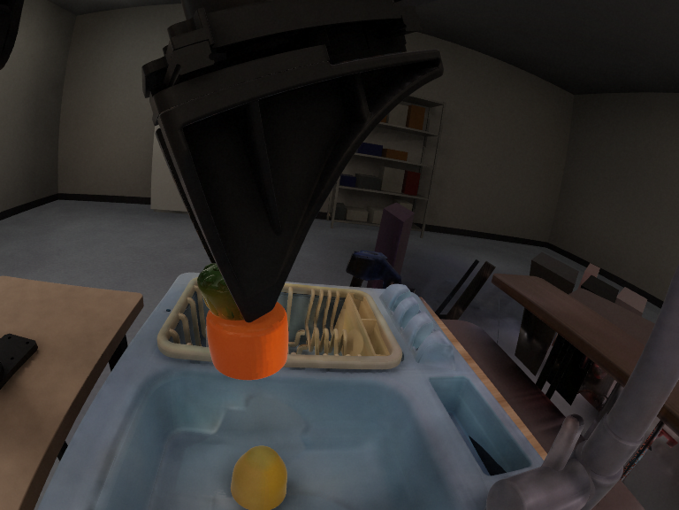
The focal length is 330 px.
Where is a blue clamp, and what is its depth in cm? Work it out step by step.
Position in the image: (379, 269)
Opposite edges: (345, 268), (396, 270)
Apparent size = sqrt((396 - 345)^2 + (270 - 268)^2) = 51 px
Actual size: about 8.2 cm
Distance = focal length * actual size / apparent size = 330 * 8.2 / 51 = 53.1 cm
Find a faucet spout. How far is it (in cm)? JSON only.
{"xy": [660, 359], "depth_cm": 7.1}
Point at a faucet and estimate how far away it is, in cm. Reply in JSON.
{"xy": [540, 490], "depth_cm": 8.1}
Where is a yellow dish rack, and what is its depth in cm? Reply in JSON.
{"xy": [361, 312], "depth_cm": 33.8}
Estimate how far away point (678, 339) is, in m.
0.066
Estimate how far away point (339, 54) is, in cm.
10.3
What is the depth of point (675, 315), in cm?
6.8
